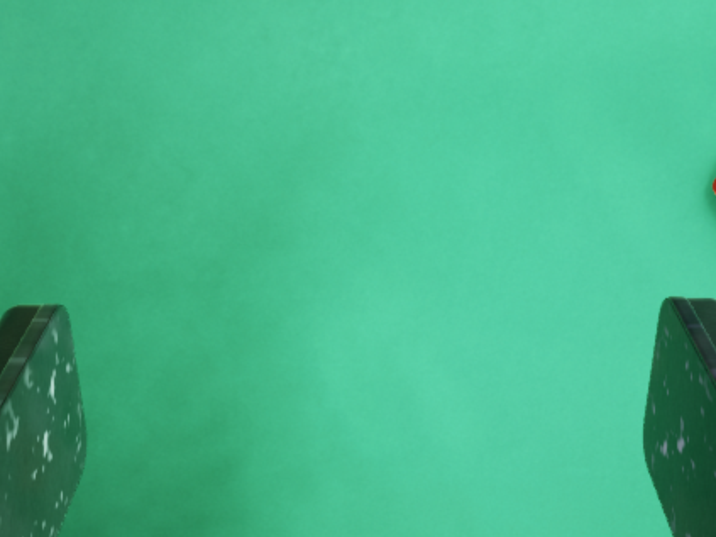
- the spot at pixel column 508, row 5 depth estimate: 35.0 centimeters.
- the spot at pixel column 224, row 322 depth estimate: 37.7 centimeters.
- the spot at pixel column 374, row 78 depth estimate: 35.3 centimeters.
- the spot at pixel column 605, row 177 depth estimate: 37.7 centimeters.
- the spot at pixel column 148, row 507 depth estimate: 40.0 centimeters.
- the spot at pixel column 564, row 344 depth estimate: 39.9 centimeters.
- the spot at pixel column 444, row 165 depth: 36.7 centimeters.
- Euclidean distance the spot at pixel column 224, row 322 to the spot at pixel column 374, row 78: 10.2 centimeters.
